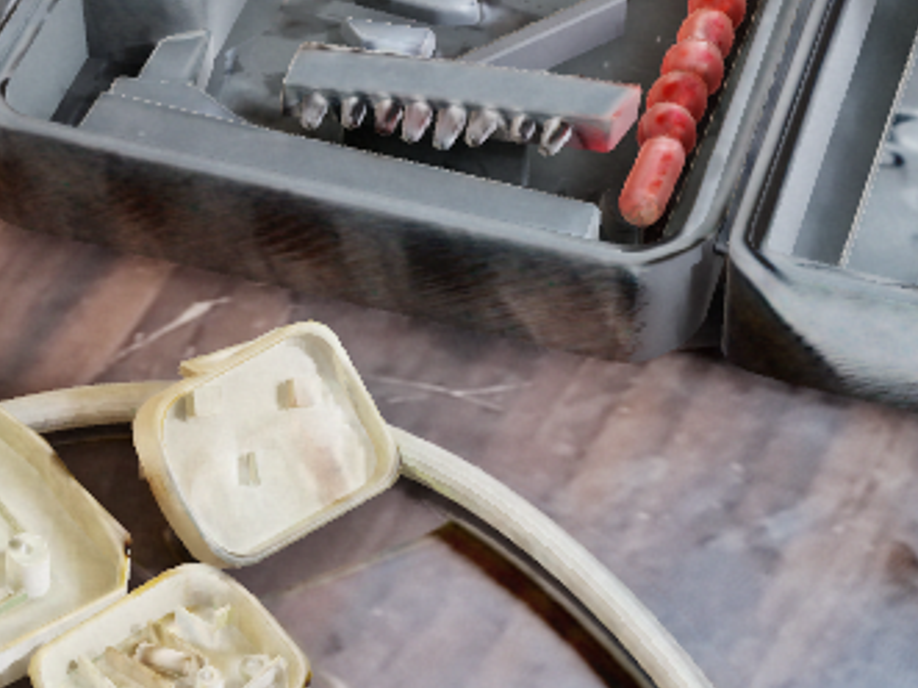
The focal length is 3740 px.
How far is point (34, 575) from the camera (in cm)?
75.1
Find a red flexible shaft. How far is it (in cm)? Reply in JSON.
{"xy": [708, 18], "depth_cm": 86.3}
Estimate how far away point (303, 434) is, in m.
0.76
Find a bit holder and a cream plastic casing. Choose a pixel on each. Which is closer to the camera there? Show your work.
Bit holder: at (536, 120), depth ≈ 82.3 cm
Cream plastic casing: at (206, 675), depth ≈ 73.2 cm
Depths: 73.2 < 82.3
Closer: cream plastic casing
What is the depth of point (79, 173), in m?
0.82
